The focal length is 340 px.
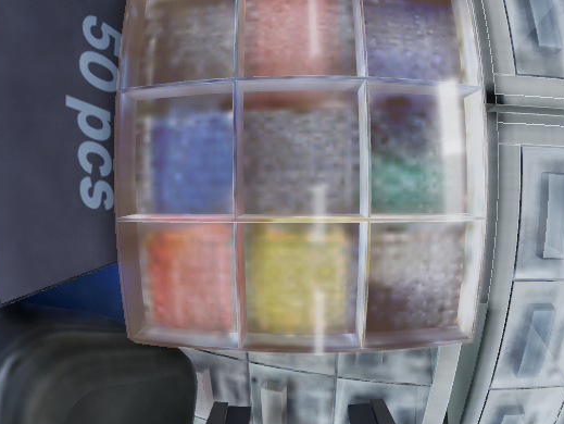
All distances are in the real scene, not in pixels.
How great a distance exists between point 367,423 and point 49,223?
0.12m

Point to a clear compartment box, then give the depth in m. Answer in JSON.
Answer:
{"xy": [283, 132], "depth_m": 0.107}

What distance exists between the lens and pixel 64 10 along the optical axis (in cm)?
8.8

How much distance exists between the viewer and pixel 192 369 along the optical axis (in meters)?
0.14

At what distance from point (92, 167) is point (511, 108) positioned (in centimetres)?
18.0

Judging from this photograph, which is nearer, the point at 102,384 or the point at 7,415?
the point at 7,415

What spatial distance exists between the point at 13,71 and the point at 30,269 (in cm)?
6.2

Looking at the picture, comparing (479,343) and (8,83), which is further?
(479,343)

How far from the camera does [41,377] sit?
0.07 m

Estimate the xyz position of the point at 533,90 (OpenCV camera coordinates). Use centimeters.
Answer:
(11.4, -5.5, 11.8)

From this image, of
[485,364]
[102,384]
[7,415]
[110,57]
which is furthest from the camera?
[485,364]

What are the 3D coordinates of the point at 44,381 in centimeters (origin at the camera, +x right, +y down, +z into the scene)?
(-6.8, 4.8, 7.2)

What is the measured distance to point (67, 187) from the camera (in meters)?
0.10

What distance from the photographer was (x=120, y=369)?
0.321 feet

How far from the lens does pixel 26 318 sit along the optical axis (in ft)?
0.31

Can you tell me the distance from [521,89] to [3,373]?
8.81 inches

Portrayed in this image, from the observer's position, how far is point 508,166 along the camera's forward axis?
5.03 inches

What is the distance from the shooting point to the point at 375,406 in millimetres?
95
